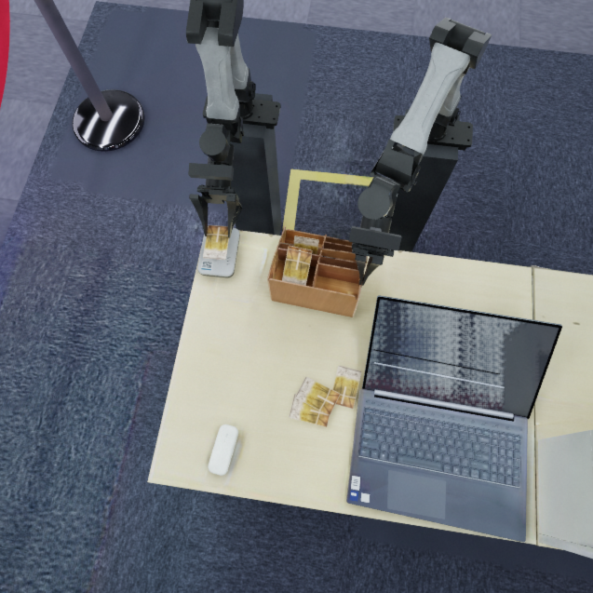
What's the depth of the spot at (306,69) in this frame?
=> 2.37 m
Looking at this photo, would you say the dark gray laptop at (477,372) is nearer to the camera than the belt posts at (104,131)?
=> yes
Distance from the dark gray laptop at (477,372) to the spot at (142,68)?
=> 2.08 m
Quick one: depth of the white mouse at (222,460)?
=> 1.09 m
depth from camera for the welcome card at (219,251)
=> 1.20 m
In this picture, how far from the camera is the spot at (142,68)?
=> 2.39 m
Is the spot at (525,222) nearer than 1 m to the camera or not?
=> no
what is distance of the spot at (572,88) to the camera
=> 2.33 m
